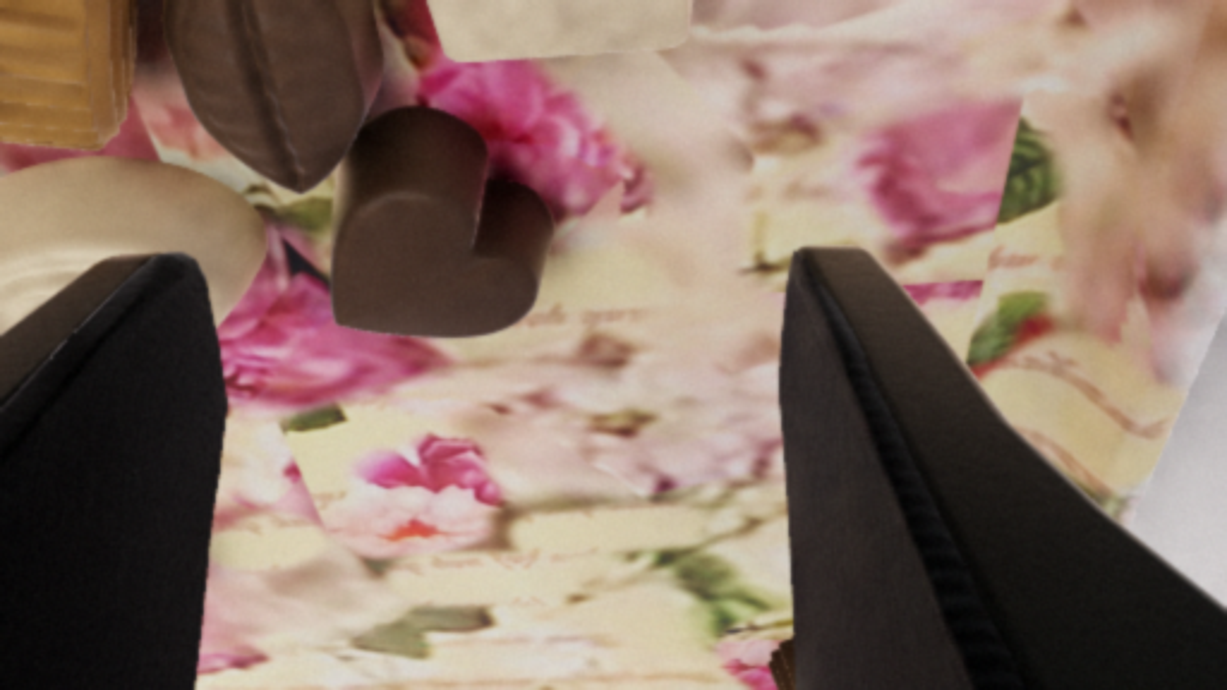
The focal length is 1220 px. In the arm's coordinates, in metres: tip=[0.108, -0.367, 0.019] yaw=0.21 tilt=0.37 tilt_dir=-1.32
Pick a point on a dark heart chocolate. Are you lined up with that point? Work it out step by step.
Dark heart chocolate: at (391, 235)
Going straight down, the gripper lands at: (519, 47)
Gap right in the image ≈ -0.015 m
Gap up in the image ≈ -0.024 m
Image right, in the arm's axes = (cos(yaw), sin(yaw)) = (cos(0.21), sin(0.21)) = (0.978, 0.208)
Image up, in the arm's axes = (-sin(yaw), cos(yaw)) = (-0.208, 0.978)
Move = gap right × image right + gap up × image up = -0.015 × (0.978, 0.208) + (-0.024) × (-0.208, 0.978) = (-0.010, -0.027) m
Goal = tip + move = (0.108, -0.367) + (-0.010, -0.027) = (0.098, -0.394) m
Length of the move = √((-0.010)² + (-0.027)²) = 0.029 m
Lined up (within 0.02 m)? 0.029 ≥ 0.02, so no
